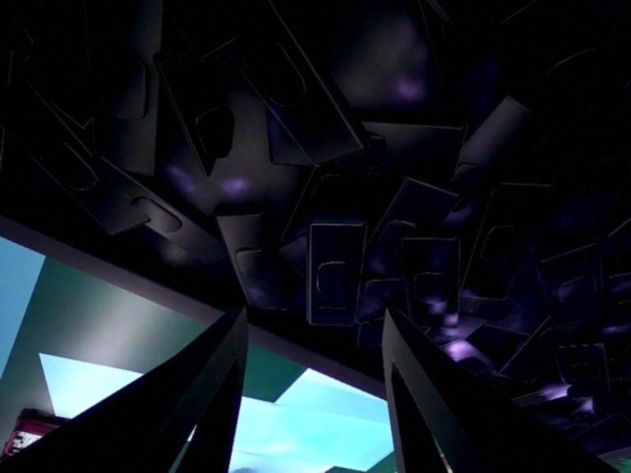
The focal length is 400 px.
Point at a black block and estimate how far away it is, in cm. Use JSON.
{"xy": [348, 229], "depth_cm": 10.5}
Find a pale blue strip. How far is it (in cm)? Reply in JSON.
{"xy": [325, 440], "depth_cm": 29.9}
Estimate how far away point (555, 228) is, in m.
0.117
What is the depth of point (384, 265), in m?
0.127
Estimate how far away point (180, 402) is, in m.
0.065
